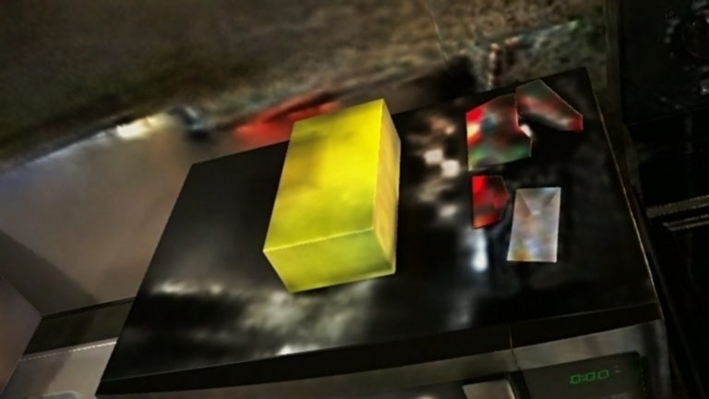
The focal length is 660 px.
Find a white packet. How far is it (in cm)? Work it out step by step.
Pixel: (534, 208)
Opposite edges: (512, 222), (558, 225)
Apparent size = √((558 - 512)² + (225 - 222)²) = 46 px
Real size ≈ 3.5 cm
Depth = focal length × real size / apparent size = 660 × 3.5 / 46 = 50.2 cm
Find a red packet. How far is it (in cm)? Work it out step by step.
Pixel: (491, 188)
Opposite edges: (473, 202), (506, 201)
Apparent size = √((506 - 473)² + (202 - 201)²) = 33 px
Real size ≈ 2.7 cm
Depth = focal length × real size / apparent size = 660 × 2.7 / 33 = 54.0 cm
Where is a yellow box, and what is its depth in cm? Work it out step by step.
Pixel: (342, 193)
Opposite edges: (277, 193), (397, 198)
Apparent size = √((397 - 277)² + (198 - 193)²) = 120 px
Real size ≈ 10.4 cm
Depth = focal length × real size / apparent size = 660 × 10.4 / 120 = 57.2 cm
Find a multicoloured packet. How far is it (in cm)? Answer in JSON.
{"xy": [487, 132], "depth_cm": 60.6}
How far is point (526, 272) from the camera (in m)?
0.480
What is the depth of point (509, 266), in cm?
48.9
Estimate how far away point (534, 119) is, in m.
0.598
